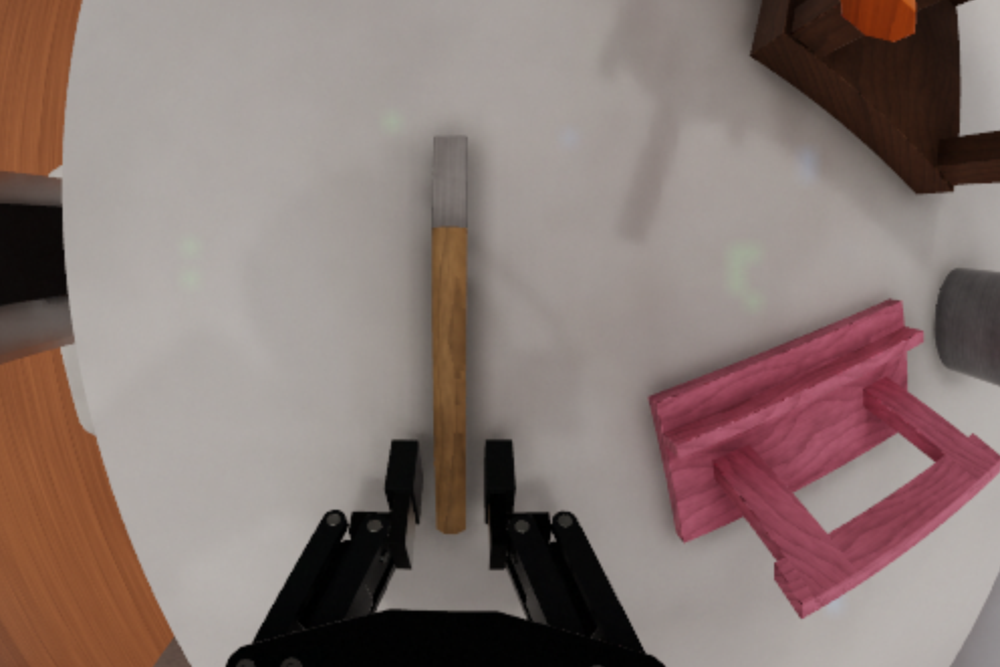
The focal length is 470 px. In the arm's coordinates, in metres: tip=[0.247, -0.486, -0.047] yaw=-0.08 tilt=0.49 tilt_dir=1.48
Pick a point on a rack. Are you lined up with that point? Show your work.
Rack: at (853, 406)
Spot straight below the gripper: (453, 446)
Gap right in the picture ≈ 0.157 m
Gap up in the picture ≈ 0.011 m
Picture right, in the arm's axes = (cos(yaw), sin(yaw)) = (cos(-0.08), sin(-0.08)) = (0.997, -0.080)
Picture up, in the arm's axes = (-sin(yaw), cos(yaw)) = (0.080, 0.997)
Move = gap right × picture right + gap up × picture up = 0.157 × (0.997, -0.080) + 0.011 × (0.080, 0.997) = (0.157, -0.002) m
New position = tip + move = (0.247, -0.486) + (0.157, -0.002) = (0.404, -0.488) m
Distance to move = √(0.157² + (-0.002)²) = 0.157 m
Lined up (within 0.02 m)? 0.157 ≥ 0.02, so no
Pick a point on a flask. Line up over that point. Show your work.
Flask: at (990, 335)
Spot straight below the gripper: (453, 446)
Gap right in the picture ≈ 0.221 m
Gap up in the picture ≈ 0.048 m
Picture right, in the arm's axes = (cos(yaw), sin(yaw)) = (cos(-0.08), sin(-0.08)) = (0.997, -0.080)
Picture up, in the arm's axes = (-sin(yaw), cos(yaw)) = (0.080, 0.997)
Move = gap right × picture right + gap up × picture up = 0.221 × (0.997, -0.080) + 0.048 × (0.080, 0.997) = (0.224, 0.030) m
New position = tip + move = (0.247, -0.486) + (0.224, 0.030) = (0.471, -0.456) m
Distance to move = √(0.224² + 0.030²) = 0.226 m
Lined up already (within 0.02 m)? 0.226 ≥ 0.02, so no
